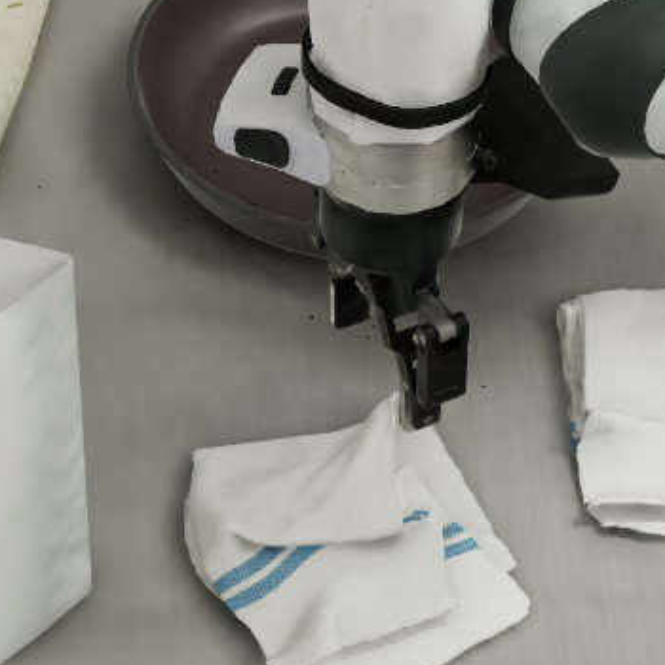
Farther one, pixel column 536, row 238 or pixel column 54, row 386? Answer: pixel column 536, row 238
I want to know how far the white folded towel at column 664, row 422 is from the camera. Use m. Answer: 1.64 metres
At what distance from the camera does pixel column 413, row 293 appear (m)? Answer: 1.38 metres
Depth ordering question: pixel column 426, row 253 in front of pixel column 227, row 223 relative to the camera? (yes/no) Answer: yes
